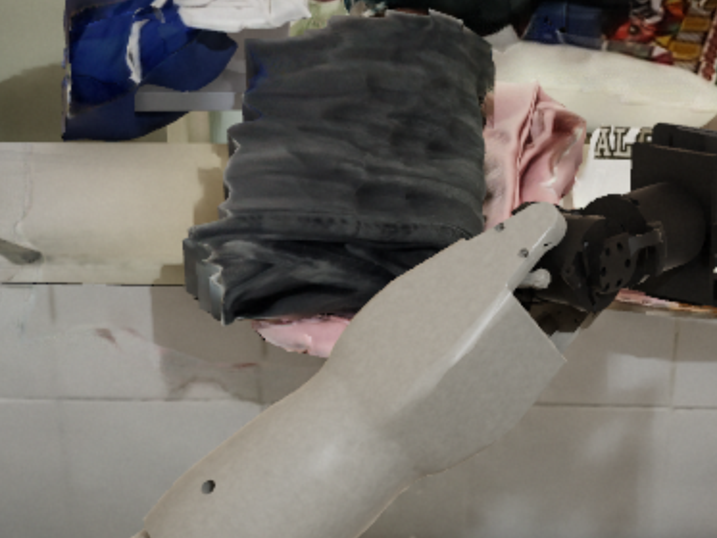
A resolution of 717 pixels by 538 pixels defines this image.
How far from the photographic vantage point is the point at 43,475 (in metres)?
2.405

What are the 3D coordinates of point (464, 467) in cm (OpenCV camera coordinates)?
(8.9, 16.7, 238.3)

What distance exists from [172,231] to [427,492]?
334 mm

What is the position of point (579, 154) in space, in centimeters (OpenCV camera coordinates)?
(17.8, -9.2, 228.5)

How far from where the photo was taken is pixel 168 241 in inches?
88.67

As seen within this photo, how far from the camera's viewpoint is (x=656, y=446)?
2.358m

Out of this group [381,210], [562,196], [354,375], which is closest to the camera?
[354,375]

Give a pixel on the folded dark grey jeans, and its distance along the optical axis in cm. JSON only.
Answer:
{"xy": [337, 185], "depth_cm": 214.9}

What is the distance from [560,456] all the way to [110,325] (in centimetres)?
39.4

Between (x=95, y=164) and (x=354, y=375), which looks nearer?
(x=354, y=375)

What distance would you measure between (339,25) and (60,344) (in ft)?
1.131

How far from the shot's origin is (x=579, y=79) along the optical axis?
3.094 m

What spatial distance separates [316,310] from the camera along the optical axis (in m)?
2.174

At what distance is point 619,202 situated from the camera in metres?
1.853

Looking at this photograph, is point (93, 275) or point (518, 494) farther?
point (518, 494)

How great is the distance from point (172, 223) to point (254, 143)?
12.2 centimetres

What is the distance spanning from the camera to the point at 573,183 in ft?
7.551

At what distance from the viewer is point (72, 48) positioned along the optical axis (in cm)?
227.9
